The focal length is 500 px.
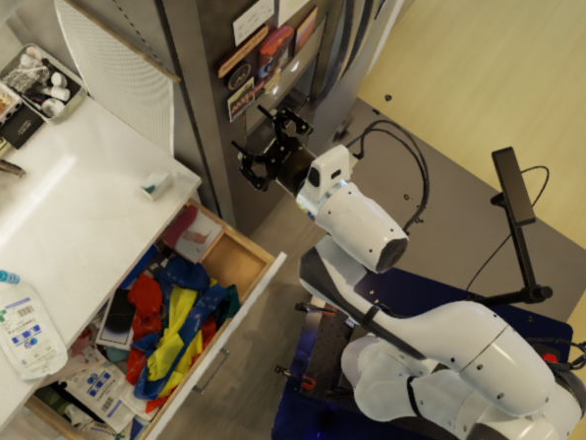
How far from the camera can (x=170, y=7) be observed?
68.0 centimetres

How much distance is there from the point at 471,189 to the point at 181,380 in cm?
169.3

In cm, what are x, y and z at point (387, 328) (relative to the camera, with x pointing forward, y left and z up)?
(80.2, -15.0, -17.2)

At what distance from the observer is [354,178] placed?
7.938 feet

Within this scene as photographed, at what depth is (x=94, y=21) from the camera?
33.91 inches

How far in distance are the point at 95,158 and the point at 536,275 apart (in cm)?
199.7

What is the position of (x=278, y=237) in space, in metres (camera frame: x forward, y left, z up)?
(2.317, 0.068, -0.083)

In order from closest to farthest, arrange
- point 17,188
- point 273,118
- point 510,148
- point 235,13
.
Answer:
1. point 235,13
2. point 273,118
3. point 510,148
4. point 17,188

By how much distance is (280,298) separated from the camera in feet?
7.381

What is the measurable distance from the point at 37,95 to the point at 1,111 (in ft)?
0.346

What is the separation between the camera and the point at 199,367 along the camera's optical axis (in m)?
1.348

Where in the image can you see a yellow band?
(166, 355)

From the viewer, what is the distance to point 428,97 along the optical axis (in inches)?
100.61

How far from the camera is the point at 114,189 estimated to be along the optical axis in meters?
1.357

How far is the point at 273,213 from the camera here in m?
2.344

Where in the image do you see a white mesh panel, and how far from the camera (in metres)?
(144, 103), 1.090 metres

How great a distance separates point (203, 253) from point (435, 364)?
0.710 metres

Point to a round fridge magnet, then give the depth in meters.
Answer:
[230,81], 0.843 meters

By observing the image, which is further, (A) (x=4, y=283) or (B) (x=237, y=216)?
(B) (x=237, y=216)

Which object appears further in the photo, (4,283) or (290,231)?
(290,231)

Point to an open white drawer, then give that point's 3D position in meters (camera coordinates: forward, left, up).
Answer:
(230, 257), at (1.539, 0.194, -0.116)
